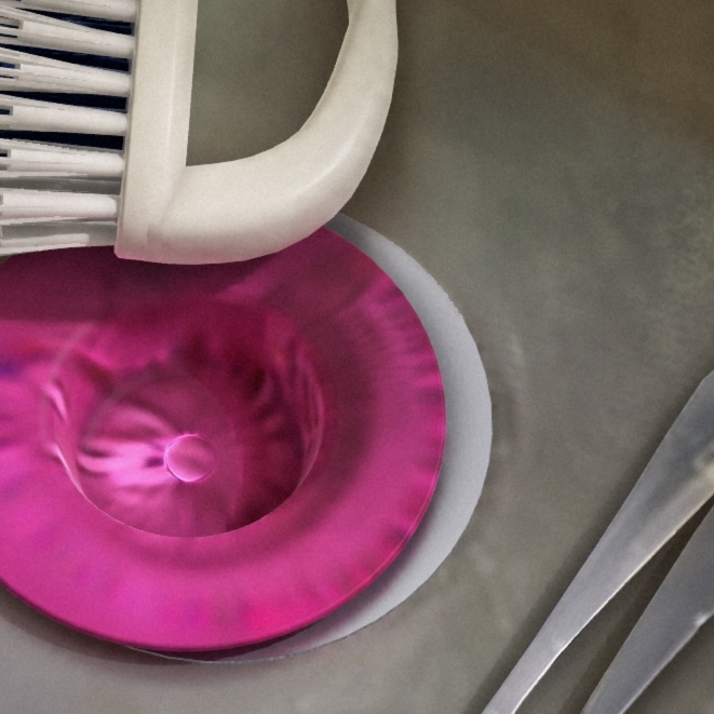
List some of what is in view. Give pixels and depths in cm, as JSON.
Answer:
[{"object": "white scrub brush", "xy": [117, 174], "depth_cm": 69.8}]

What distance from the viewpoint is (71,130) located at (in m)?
0.697

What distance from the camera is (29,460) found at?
2.316 ft

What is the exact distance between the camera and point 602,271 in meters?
0.740

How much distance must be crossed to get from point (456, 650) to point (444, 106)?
0.133 meters

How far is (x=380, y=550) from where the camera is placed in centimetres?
69.9

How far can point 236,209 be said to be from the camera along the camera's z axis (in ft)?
2.297

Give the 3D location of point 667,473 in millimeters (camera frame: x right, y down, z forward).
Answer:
(65, 25, 708)

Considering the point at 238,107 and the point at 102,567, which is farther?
the point at 238,107

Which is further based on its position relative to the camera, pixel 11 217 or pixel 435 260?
pixel 435 260

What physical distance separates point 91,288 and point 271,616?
0.284ft

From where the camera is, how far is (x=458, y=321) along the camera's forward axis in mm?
733

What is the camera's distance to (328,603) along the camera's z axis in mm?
692

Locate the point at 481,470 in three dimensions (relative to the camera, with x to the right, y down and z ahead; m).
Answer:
(0.026, 0.024, 0.716)

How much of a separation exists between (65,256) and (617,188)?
0.405ft

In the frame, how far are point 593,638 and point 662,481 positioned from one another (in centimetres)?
3.7

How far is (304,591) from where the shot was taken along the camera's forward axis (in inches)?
27.30
